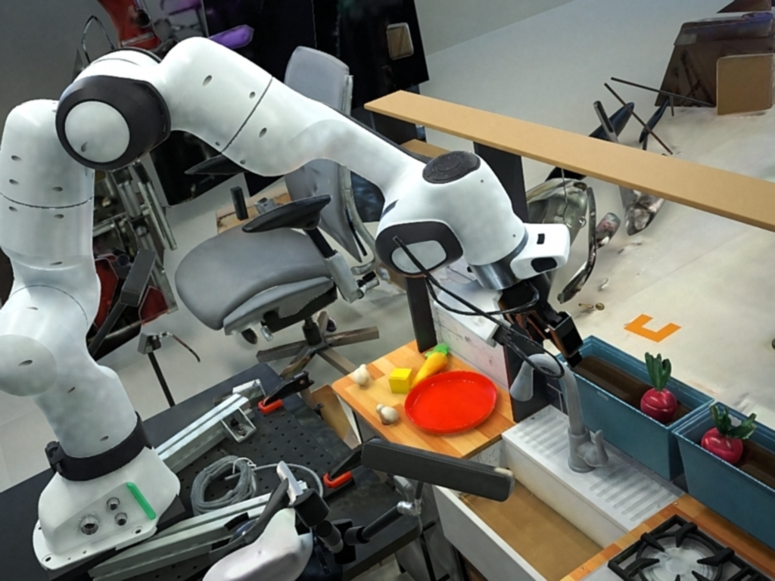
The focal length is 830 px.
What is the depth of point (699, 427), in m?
1.21
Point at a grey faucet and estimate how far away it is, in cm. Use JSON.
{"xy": [571, 396], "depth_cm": 133.0}
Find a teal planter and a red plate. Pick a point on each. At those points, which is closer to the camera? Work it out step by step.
Teal planter: pixel (731, 501), depth ≈ 115.4 cm
Red plate: pixel (434, 406), depth ≈ 163.3 cm
Comparison: 115.4 < 163.3
Closer to the camera: teal planter
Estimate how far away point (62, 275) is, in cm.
110.1
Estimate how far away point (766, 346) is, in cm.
244.9
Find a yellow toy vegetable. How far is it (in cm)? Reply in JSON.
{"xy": [431, 366], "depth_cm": 170.6}
